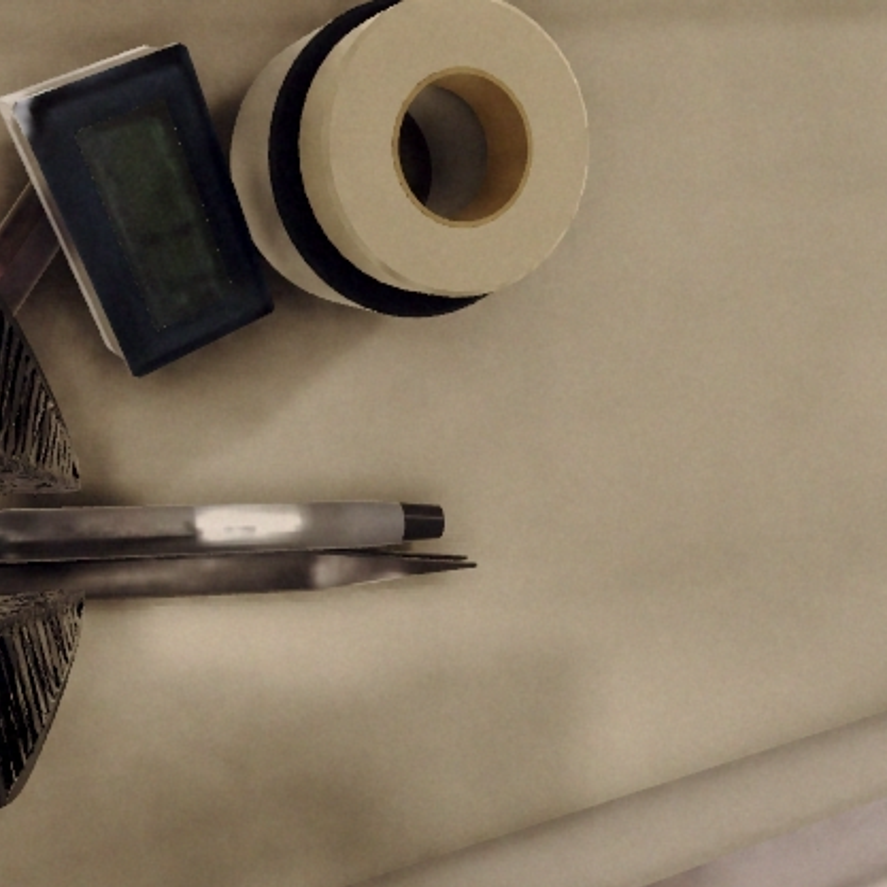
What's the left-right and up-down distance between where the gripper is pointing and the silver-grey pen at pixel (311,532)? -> Slide 4.2 cm right and 0.1 cm up.
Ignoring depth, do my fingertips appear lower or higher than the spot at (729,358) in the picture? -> In the picture, the fingertips appear lower than the spot at (729,358).
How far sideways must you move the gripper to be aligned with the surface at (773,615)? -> Roughly 15.4 cm right.
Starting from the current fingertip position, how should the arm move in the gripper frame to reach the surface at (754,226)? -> Go 14.2 cm right, 7.6 cm up and 7.2 cm forward.
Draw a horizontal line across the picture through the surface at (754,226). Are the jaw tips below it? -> Yes.
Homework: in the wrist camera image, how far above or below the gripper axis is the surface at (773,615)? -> I'd say 2.2 cm down.
